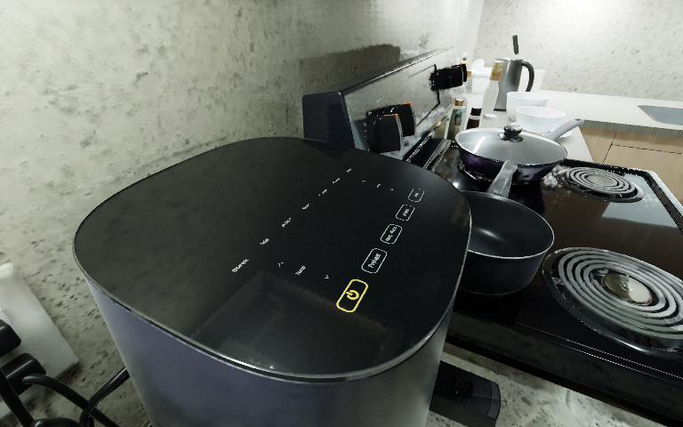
Which of the spot at (622,376) or the dark purple pan near (481,165) is the shorter distance from the camera?
Answer: The spot at (622,376)
Which is closer to the camera if you compare the tall bottle near (487,95) and the small white bowl near (511,108)?
Answer: The tall bottle
which one closer to camera, the spot at (668,367) or the black air fryer near (379,247)?
Answer: The black air fryer near (379,247)
What distance separates the spot at (520,423) from the camera? Measure in mm.
Answer: 390 millimetres
What is the distance between the camera and the spot at (25,341)? Measure in mm.
Answer: 247 millimetres
need distance the dark purple pan near (481,165) to the small white bowl near (511,108)
Measure in mm.
Answer: 884 millimetres
How do the spot at (80,421) and the spot at (462,65) compare, which is closer to the camera?
Answer: The spot at (80,421)
